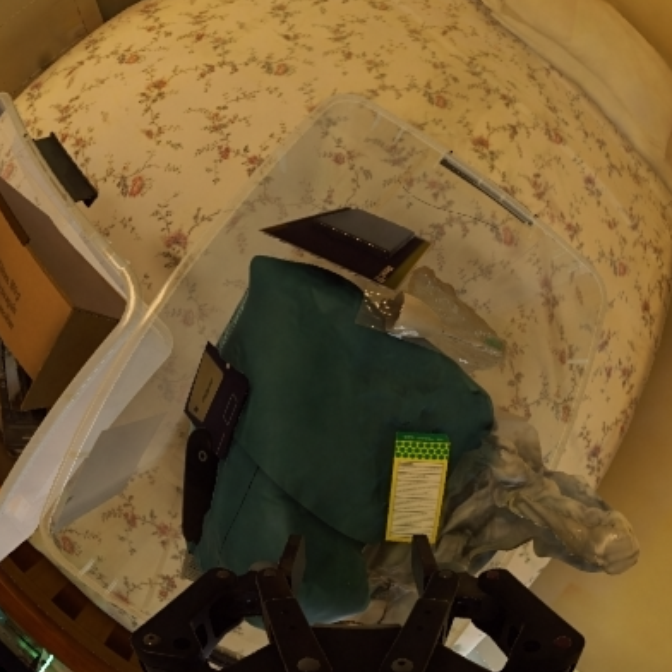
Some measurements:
Of the surface at (654, 333) and the dark package @ (340, 240), the shallower in depth is the dark package @ (340, 240).
Of the pillow @ (636, 108) and the black oval case @ (199, 448), the shallower in depth is the black oval case.
Of the surface at (237, 55) and the surface at (300, 348), the shallower in depth is the surface at (300, 348).
Of the yellow box @ (414, 513) and the surface at (170, 191), the shallower in depth is the yellow box @ (414, 513).
